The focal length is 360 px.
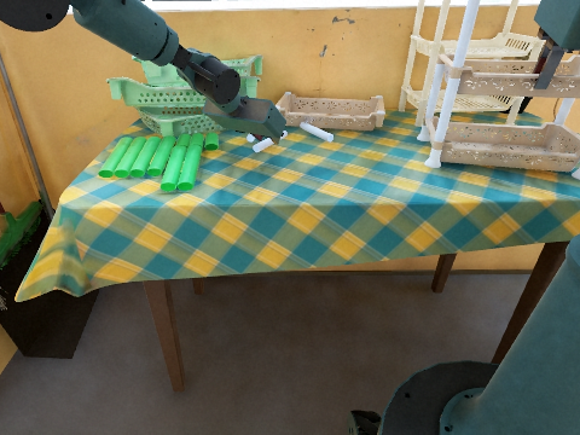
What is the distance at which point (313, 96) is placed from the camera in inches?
42.03

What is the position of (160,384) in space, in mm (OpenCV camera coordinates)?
(-372, 478, 997)

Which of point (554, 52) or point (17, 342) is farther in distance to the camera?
point (17, 342)

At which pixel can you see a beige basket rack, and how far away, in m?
(578, 82), 0.645 m

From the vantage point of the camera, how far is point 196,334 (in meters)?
1.155

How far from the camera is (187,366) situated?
3.451 ft

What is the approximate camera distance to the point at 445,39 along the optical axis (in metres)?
1.018

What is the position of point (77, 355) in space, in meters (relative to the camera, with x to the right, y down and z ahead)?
(-0.658, 0.429, 1.059)

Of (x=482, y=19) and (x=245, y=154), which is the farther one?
(x=482, y=19)

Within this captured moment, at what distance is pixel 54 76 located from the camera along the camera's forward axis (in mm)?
976

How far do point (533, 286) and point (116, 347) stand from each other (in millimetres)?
1150

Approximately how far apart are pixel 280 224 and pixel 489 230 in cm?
36.3

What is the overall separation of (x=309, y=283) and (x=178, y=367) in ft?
1.997

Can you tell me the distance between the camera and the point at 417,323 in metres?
1.246

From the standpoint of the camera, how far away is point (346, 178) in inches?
27.19

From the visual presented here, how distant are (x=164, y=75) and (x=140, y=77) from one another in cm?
30.3

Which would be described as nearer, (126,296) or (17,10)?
(17,10)

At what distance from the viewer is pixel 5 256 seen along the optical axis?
0.937m
